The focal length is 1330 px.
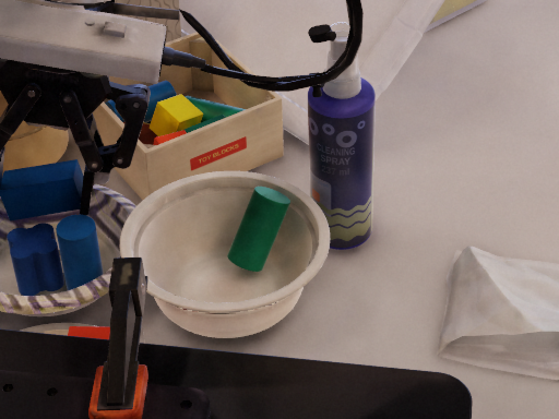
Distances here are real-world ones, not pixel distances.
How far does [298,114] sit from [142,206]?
8.16 inches

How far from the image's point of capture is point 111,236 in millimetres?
1060

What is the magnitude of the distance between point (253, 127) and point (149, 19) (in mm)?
159

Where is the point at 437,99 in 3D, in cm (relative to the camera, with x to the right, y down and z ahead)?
(14.3, -10.0, 120.7)

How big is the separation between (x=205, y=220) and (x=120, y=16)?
0.746 ft

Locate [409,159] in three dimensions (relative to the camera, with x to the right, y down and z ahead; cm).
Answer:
(11.2, -4.3, 114.1)

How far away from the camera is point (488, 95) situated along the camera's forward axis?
1.210m

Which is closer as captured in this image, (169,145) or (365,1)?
(169,145)

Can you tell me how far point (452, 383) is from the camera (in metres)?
0.757

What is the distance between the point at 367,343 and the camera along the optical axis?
0.979 meters

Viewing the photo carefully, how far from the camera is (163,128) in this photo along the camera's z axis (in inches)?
44.55

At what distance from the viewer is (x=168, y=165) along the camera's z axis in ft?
3.541

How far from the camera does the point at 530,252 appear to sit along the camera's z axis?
104.9 centimetres

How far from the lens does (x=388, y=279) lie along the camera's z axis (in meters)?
1.029

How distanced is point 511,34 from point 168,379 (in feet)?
2.142

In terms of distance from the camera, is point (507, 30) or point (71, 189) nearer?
point (71, 189)

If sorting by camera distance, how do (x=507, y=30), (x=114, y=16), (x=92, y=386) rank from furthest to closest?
1. (x=507, y=30)
2. (x=114, y=16)
3. (x=92, y=386)
